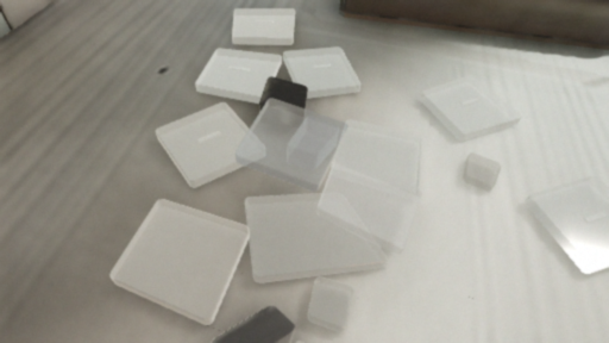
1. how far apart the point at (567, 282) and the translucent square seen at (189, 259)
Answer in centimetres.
12.6 cm
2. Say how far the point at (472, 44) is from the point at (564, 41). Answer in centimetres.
5.6 cm
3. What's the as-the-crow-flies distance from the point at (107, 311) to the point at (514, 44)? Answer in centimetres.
24.5 cm
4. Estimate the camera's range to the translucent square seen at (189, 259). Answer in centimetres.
12.3 cm
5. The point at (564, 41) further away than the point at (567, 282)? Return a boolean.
true
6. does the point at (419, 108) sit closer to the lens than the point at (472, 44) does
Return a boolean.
true
